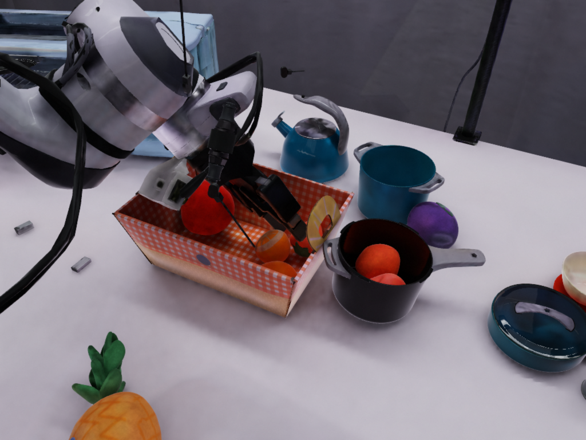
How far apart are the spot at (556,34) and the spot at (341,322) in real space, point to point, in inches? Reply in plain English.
I'd say 39.0 in.
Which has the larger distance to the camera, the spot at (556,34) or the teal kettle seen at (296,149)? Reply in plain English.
the spot at (556,34)
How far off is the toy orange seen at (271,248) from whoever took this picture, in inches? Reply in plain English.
Looks like 25.0 in.
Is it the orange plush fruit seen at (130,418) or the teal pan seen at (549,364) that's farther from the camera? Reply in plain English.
The teal pan is farther.
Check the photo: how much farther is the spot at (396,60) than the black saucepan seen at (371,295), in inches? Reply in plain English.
33.2 in more distance.
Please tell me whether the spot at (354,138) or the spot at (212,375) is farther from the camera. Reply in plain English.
Looks like the spot at (354,138).
